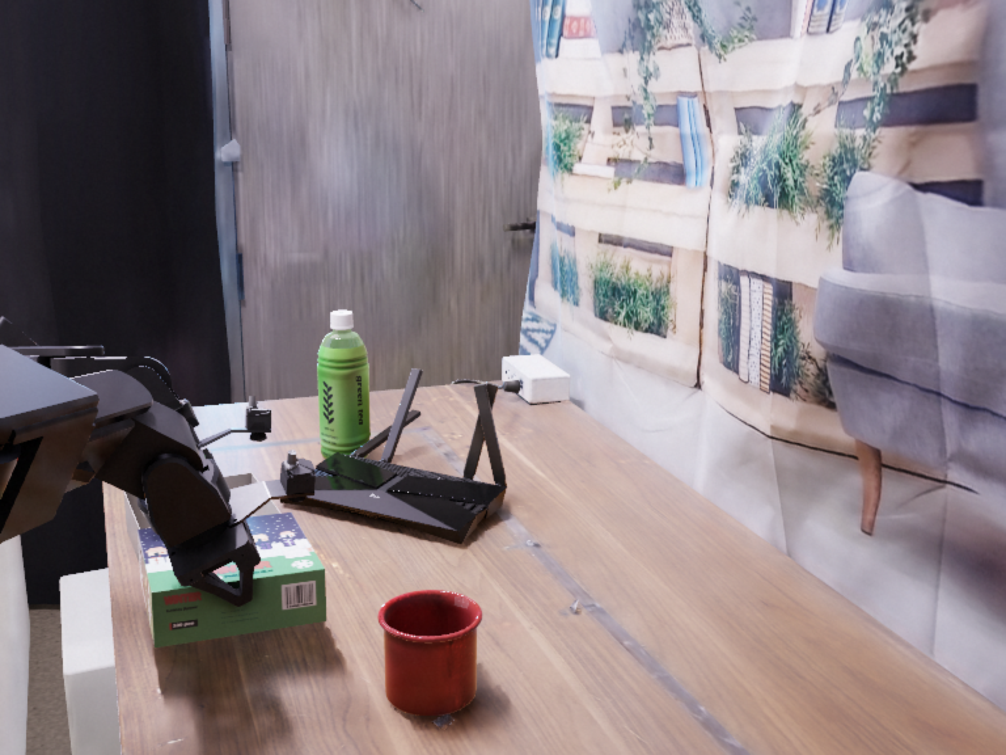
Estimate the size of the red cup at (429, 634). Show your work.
Physical size: about 11.4 cm
Opposite edges: (429, 589), (429, 715)
Size in the image = 715 - 589 = 126 px
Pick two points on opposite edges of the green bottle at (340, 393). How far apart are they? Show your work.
Physical size: about 6.9 cm
Opposite edges: (318, 394), (369, 392)
Size in the image = sqrt((369 - 318)^2 + (394 - 392)^2) = 51 px
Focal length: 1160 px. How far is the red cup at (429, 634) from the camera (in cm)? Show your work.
Distance = focal length * physical size / size in the image = 1160 * 11.4 / 126 = 105.0 cm
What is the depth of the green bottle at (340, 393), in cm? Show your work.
Distance = focal length * physical size / size in the image = 1160 * 6.9 / 51 = 156.9 cm
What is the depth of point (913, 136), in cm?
100.6
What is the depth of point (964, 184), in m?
0.982
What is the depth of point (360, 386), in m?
1.588
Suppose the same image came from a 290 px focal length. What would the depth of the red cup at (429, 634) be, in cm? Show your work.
Distance = focal length * physical size / size in the image = 290 * 11.4 / 126 = 26.2 cm
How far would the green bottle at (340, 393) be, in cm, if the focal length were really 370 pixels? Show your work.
Distance = focal length * physical size / size in the image = 370 * 6.9 / 51 = 50.1 cm
